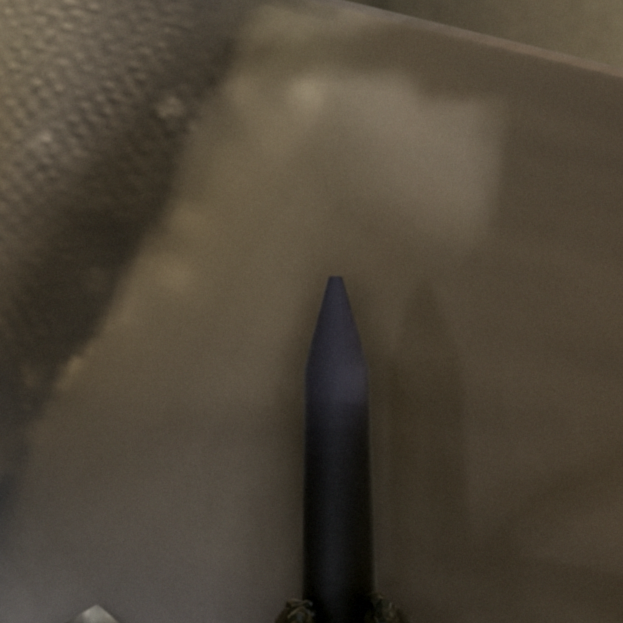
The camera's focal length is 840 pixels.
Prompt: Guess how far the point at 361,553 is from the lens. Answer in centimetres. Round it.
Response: 10

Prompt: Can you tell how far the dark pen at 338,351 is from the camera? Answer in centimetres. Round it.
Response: 11

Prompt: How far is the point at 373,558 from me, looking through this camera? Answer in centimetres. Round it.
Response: 11

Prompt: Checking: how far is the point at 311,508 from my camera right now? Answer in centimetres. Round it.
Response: 11

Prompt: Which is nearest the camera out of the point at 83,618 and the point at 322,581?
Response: point at 322,581

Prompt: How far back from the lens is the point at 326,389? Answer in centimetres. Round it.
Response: 11

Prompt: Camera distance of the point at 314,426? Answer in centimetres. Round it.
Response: 11

